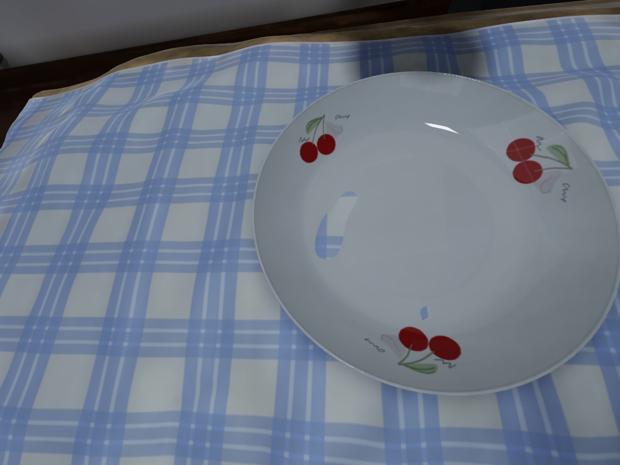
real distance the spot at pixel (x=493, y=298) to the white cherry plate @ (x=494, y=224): 47 millimeters
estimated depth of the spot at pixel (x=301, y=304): 135 millimeters
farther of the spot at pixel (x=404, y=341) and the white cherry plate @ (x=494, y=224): the white cherry plate @ (x=494, y=224)
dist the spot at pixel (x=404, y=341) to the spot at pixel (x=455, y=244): 68 millimeters
